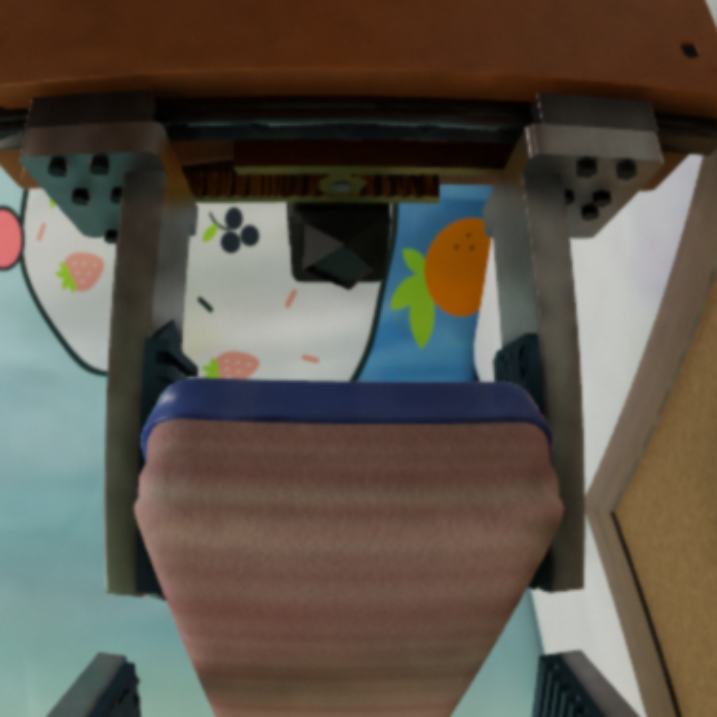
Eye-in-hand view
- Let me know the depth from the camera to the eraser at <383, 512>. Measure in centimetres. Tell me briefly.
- Depth: 7.2 cm.
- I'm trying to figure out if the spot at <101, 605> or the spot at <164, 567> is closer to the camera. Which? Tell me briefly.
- The spot at <164, 567> sits closer.
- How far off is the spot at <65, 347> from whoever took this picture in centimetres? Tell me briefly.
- I'd estimate 60.5 cm.
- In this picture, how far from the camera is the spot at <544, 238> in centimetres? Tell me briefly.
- Estimated at 10.4 cm.
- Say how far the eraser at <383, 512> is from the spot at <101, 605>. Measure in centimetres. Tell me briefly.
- Straight line: 38.9 cm.
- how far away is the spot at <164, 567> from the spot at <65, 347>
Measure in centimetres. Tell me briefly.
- I get 59.4 cm.
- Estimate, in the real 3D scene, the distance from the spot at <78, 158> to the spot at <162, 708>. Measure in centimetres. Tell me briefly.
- Around 36.7 cm.
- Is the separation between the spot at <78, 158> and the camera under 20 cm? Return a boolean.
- true
